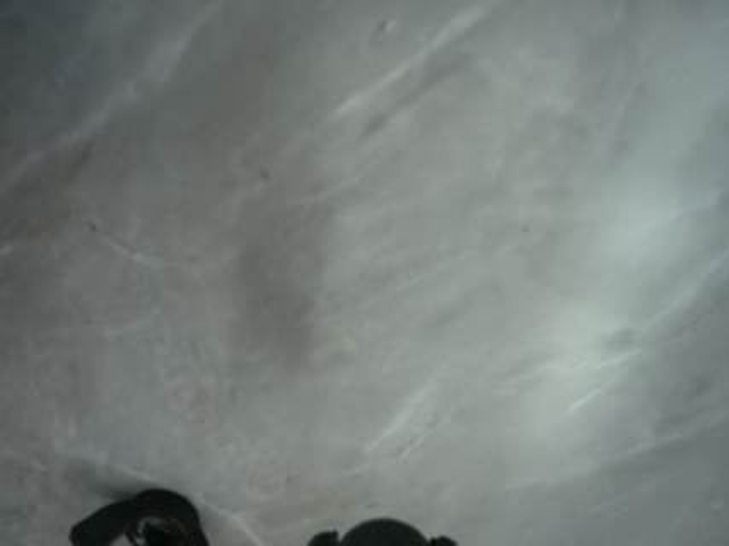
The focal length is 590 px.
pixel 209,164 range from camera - 13 cm
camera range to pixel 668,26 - 11 cm
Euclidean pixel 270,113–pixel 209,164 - 2 cm
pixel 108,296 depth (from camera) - 15 cm
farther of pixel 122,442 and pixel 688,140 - pixel 122,442
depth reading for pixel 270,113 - 13 cm
